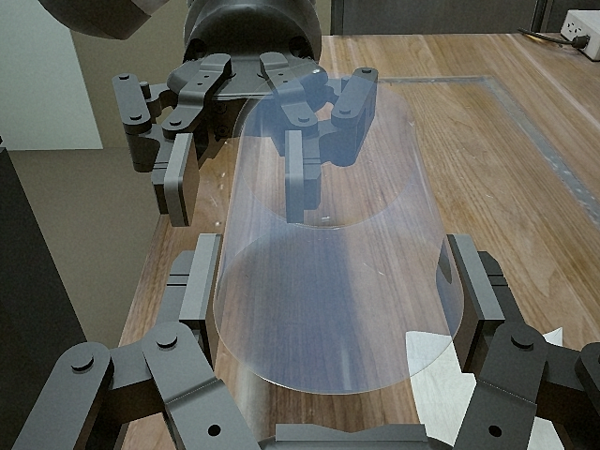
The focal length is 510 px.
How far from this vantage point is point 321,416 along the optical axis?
36.3 centimetres

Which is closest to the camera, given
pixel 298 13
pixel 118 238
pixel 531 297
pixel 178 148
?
pixel 178 148

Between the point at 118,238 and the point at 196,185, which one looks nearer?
the point at 196,185

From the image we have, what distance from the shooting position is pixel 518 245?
19.89 inches

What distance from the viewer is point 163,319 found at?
0.437 feet

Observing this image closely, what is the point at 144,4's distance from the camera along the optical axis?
1.217 feet

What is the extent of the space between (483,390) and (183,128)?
15.6cm

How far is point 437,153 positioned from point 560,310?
0.267m

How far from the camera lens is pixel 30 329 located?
0.718 m

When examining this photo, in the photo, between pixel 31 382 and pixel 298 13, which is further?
pixel 31 382

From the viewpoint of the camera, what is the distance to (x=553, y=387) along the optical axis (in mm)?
119

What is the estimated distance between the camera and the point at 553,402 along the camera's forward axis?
0.122 meters

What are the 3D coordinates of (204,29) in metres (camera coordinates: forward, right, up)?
(0.270, -0.050, 0.104)

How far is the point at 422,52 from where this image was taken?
918 mm

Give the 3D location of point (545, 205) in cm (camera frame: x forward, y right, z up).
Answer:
(55.6, 26.7, 2.1)

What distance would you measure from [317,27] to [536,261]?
1.034ft

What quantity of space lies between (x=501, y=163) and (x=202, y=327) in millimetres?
571
